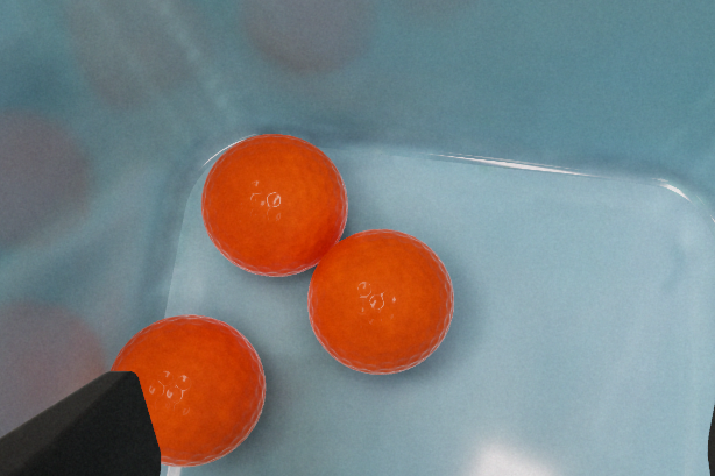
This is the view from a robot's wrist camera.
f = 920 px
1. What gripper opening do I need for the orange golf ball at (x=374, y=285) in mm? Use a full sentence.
From the image, the width of the orange golf ball at (x=374, y=285) is estimated at 42 millimeters.
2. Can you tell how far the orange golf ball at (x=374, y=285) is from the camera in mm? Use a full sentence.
From the look of it, the orange golf ball at (x=374, y=285) is 253 millimeters from the camera.
